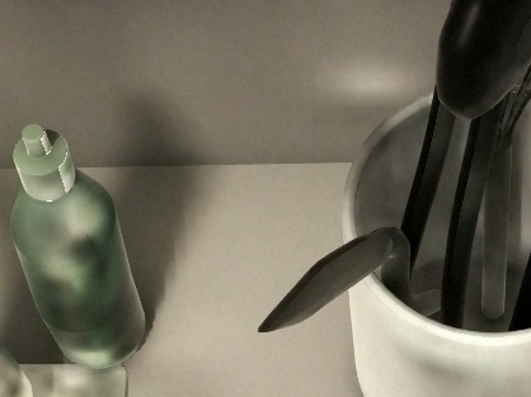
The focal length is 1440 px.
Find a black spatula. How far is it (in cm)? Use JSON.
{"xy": [365, 254], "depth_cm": 50.9}
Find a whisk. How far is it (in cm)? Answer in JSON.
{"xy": [497, 203], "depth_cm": 66.4}
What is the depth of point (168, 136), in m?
0.791
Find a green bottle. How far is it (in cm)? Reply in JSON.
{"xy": [87, 315], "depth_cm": 70.7}
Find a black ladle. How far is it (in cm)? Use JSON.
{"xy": [493, 46], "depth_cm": 47.8}
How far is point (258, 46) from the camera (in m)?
0.709
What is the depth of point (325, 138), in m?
0.793
